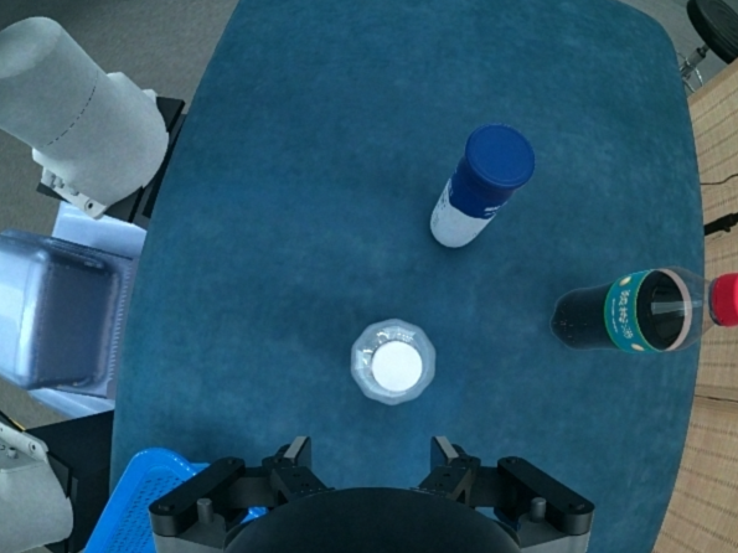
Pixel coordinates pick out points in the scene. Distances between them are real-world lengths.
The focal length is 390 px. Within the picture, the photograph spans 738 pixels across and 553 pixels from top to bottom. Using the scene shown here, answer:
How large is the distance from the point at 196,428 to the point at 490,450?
31.5 cm

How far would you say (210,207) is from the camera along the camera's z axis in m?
0.41

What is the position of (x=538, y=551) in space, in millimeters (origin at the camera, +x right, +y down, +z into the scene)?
(49, 79, 87)

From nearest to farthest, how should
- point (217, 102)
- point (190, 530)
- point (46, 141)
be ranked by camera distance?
point (190, 530), point (46, 141), point (217, 102)

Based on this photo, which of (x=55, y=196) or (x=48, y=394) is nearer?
(x=55, y=196)

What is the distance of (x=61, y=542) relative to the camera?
34.1 cm

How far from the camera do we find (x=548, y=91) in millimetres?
435

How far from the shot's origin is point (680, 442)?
0.36 m

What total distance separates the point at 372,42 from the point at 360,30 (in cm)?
2.9

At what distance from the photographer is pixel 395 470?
0.37 m

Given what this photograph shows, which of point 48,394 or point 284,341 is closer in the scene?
point 284,341

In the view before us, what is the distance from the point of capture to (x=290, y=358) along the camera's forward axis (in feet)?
1.28

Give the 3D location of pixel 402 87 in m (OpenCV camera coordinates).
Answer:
(0.040, -0.227, 0.435)

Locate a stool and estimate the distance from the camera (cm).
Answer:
(711, 15), 78.3 cm

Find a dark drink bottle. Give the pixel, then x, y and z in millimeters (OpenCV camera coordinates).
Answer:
(638,325), at (189, 34, 231)

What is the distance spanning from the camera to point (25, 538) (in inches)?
10.55

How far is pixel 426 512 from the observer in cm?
6.0

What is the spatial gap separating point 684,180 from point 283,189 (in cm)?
53.5

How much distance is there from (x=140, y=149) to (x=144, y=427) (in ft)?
1.04
